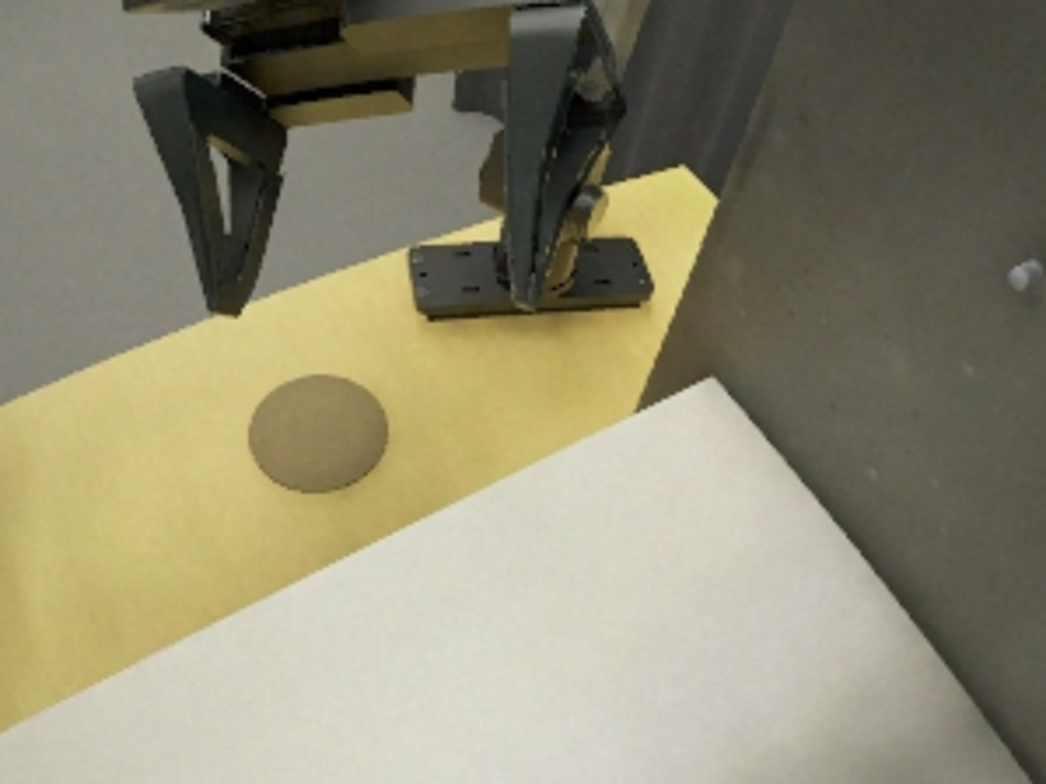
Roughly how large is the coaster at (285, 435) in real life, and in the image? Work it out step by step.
Physical size ≈ 10.2 cm
Edges: (249, 434), (388, 434)
Size in the image = 388 − 249 = 139 px
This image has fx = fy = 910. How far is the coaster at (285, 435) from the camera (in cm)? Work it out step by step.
Distance = focal length × physical size / size in the image = 910 × 10.2 / 139 = 66.8 cm
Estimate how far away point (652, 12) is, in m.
1.430
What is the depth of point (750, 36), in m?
1.233
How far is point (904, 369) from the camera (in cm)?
21.3
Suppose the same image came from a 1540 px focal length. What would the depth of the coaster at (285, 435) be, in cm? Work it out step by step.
Distance = focal length × physical size / size in the image = 1540 × 10.2 / 139 = 113.0 cm
